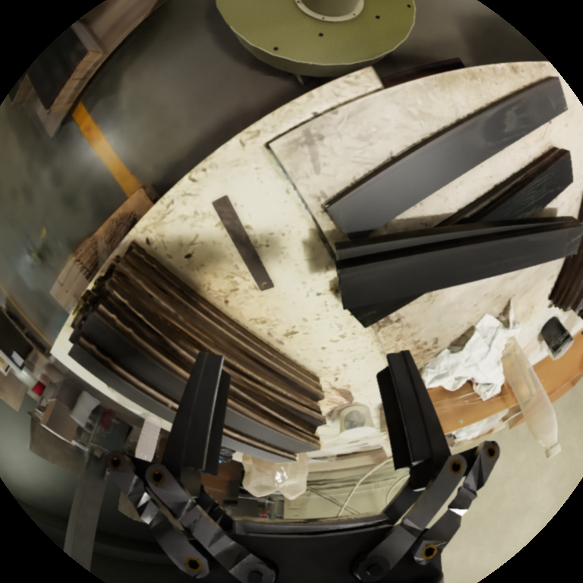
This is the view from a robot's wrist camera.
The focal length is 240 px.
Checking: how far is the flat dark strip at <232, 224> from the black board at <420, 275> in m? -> 0.200 m
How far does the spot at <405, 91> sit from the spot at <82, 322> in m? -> 0.379 m
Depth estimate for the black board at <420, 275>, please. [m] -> 0.203 m
